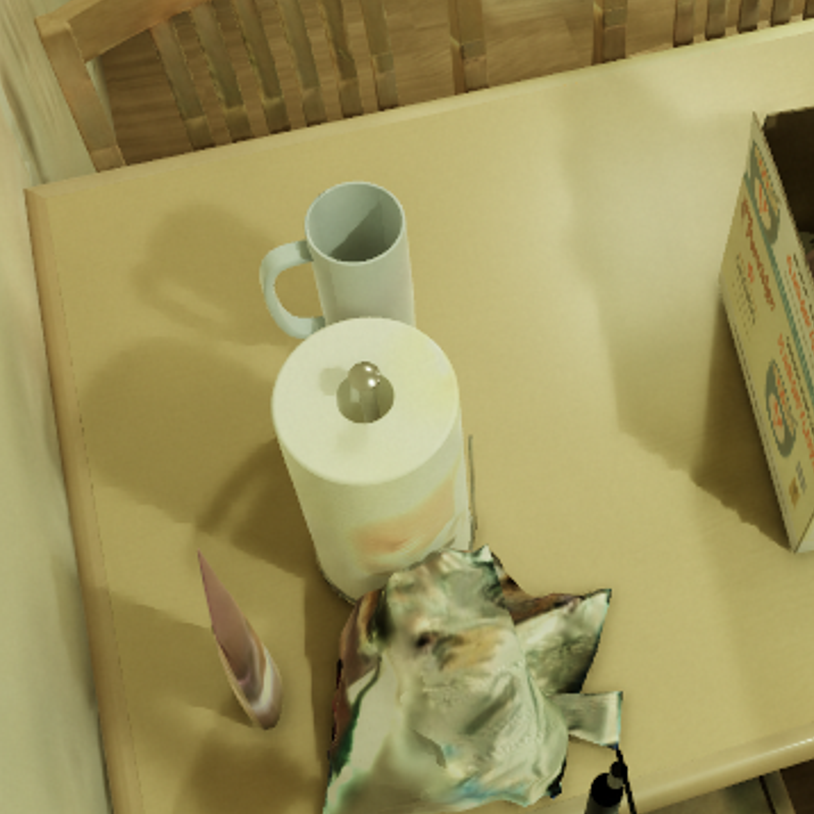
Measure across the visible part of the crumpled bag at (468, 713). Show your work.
Physical size ~ 20.4 cm
Edges: (454, 548), (477, 806)
Size in pixels = sqrt((477 - 454)**2 + (806 - 548)**2) = 259 px
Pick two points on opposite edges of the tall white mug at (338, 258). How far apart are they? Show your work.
Physical size ~ 12.3 cm
Edges: (259, 267), (408, 251)
Size in pixels = sqrt((408 - 259)**2 + (267 - 251)**2) = 150 px
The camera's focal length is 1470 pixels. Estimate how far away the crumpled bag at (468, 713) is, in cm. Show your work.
Depth = focal length * physical size / size in pixels = 1470 * 20.4 / 259 = 115.8 cm
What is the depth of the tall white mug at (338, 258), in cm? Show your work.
Depth = focal length * physical size / size in pixels = 1470 * 12.3 / 150 = 120.5 cm
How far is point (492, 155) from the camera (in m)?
1.534
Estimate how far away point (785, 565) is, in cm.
132.8
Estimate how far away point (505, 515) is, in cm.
133.7
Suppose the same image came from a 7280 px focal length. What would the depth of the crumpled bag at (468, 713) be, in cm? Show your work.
Depth = focal length * physical size / size in pixels = 7280 * 20.4 / 259 = 573.4 cm
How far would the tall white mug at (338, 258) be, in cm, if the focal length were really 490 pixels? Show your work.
Depth = focal length * physical size / size in pixels = 490 * 12.3 / 150 = 40.2 cm
